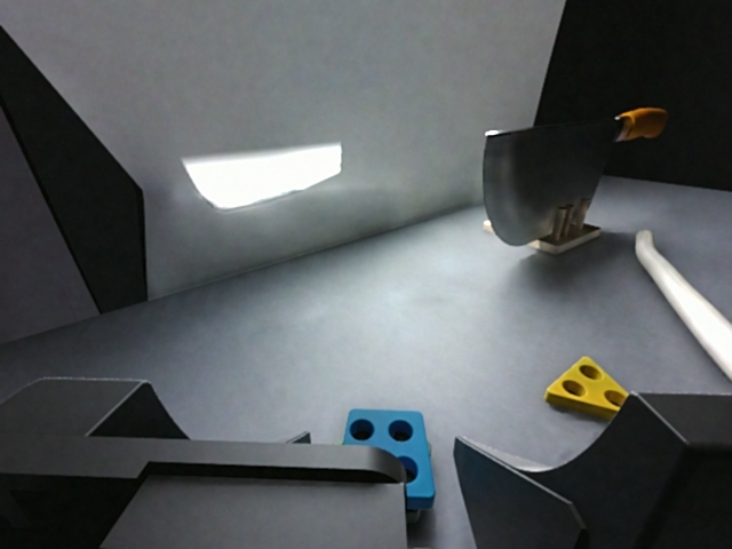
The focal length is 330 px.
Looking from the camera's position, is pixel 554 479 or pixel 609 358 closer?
pixel 554 479

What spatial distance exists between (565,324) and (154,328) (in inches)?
13.24

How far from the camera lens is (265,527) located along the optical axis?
0.033 m

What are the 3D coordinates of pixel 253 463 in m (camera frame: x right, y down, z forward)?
(-0.013, 0.021, 0.037)

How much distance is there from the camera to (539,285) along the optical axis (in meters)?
0.326

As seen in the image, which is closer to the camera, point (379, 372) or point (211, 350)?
point (379, 372)

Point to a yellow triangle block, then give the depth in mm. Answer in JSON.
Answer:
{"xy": [578, 383], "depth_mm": 202}

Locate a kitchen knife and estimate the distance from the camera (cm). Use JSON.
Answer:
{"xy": [532, 192], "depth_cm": 33.5}

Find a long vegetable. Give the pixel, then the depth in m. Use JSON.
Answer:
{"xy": [682, 293], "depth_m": 0.273}

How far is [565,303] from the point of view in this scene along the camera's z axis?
0.971ft

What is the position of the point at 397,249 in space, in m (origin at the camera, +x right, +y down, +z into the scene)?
(0.039, -0.030, 0.410)

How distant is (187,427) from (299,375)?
0.227 ft

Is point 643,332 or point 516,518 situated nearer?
point 516,518

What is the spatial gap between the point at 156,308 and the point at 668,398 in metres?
0.346

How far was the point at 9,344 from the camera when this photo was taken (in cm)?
25.9

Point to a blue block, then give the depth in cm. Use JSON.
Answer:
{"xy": [419, 461], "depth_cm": 15.0}

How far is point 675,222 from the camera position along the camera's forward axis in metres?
0.479

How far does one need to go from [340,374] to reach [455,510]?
0.336 ft

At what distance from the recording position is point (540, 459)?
16.9cm

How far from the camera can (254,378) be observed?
0.731 feet

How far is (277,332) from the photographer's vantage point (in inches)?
10.51

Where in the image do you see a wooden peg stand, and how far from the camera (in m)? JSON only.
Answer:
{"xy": [574, 231], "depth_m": 0.424}
